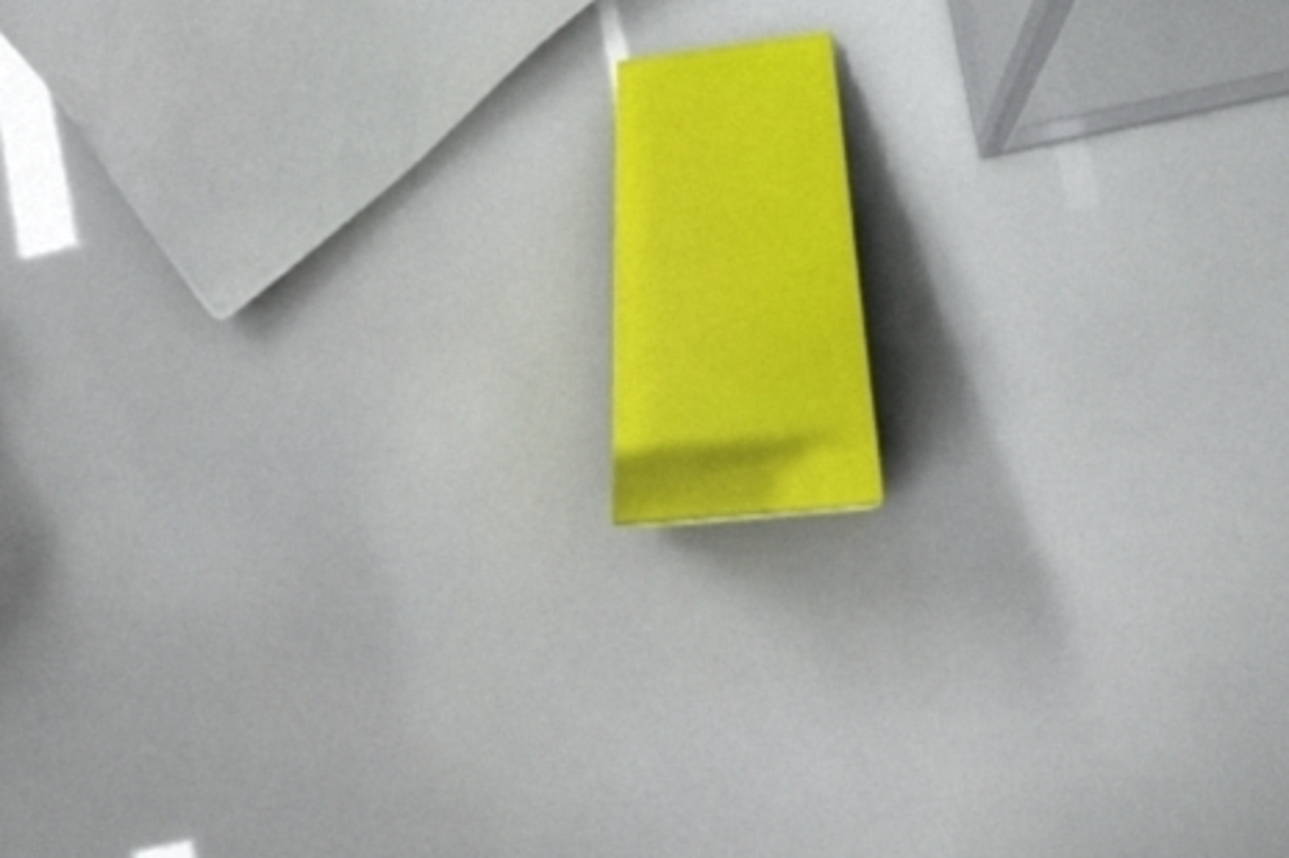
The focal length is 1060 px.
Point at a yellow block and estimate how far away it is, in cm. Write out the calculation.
Position in the image: (715, 181)
Edge pixels: (614, 290), (857, 270)
Apparent span = sqrt((857 - 614)^2 + (290 - 270)^2) = 244 px
Real span ≈ 2.9 cm
Depth = focal length * real span / apparent span = 1060 * 2.9 / 244 = 12.6 cm
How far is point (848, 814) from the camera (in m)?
0.137
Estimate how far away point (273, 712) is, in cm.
14.8
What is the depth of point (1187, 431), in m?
0.134
